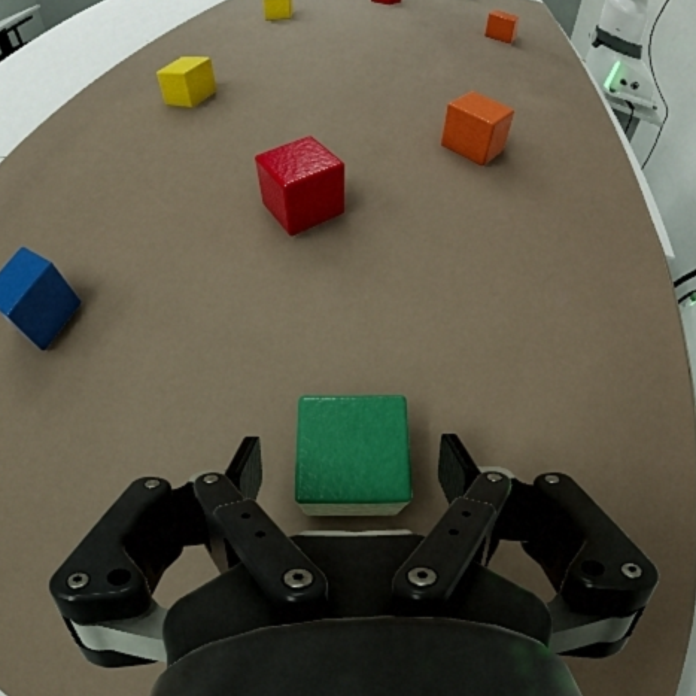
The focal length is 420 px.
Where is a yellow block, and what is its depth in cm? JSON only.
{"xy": [182, 88], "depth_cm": 39.5}
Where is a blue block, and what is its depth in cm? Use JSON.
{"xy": [39, 312], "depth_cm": 23.5}
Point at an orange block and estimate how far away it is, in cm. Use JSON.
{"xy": [480, 142], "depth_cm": 33.1}
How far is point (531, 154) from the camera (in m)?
0.368
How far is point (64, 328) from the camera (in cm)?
26.2
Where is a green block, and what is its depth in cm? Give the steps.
Position in the image: (368, 473)
Edge pixels: (296, 455), (409, 455)
Size in the image = 409 - 296 = 113 px
Actual size ≈ 4.8 cm
Distance from the camera = focal length · actual size / size in the image = 420 · 4.8 / 113 = 17.8 cm
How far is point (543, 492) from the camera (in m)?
0.111
